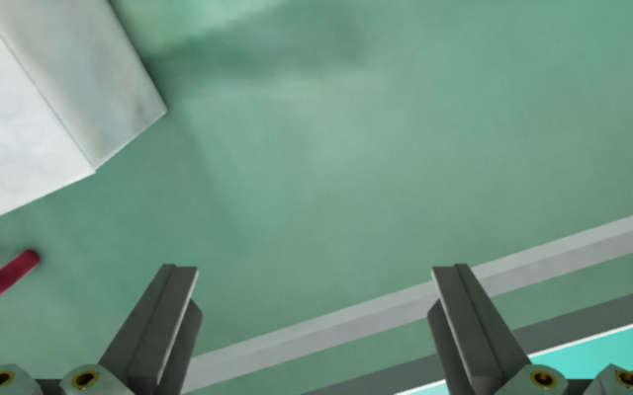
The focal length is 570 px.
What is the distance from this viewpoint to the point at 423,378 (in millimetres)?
361

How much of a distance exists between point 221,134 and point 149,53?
188 mm

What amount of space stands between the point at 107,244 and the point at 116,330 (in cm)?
21.1

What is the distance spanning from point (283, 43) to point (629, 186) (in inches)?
28.23

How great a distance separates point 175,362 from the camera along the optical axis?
0.168 meters

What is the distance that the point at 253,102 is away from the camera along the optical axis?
103.1 cm

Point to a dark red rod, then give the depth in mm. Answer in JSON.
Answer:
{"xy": [11, 269], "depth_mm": 1077}

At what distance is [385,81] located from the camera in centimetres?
101.6

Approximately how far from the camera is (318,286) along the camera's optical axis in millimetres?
1186

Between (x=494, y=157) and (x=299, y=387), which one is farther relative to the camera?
(x=299, y=387)

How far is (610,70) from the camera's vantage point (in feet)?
3.308

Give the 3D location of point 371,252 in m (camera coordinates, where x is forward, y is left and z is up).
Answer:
(1.154, -0.112, -0.112)

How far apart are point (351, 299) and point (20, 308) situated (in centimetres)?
70.8

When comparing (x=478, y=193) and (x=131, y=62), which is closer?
(x=131, y=62)

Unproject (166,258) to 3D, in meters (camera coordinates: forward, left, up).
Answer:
(1.159, 0.307, -0.125)

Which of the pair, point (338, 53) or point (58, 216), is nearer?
point (338, 53)

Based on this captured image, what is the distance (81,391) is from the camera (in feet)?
0.420

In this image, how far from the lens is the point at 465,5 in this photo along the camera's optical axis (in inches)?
37.99
